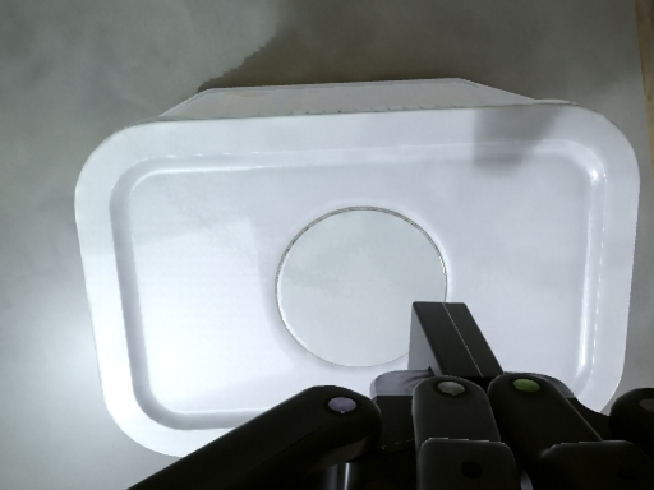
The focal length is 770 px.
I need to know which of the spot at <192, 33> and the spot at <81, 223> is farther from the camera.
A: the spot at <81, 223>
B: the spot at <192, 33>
B: the spot at <192, 33>
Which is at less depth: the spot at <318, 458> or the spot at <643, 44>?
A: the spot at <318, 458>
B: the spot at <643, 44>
A: the spot at <318, 458>
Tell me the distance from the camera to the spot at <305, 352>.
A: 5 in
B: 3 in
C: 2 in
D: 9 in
D: 9 in
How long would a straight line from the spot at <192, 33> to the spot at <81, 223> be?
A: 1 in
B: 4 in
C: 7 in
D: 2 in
C: 7 in
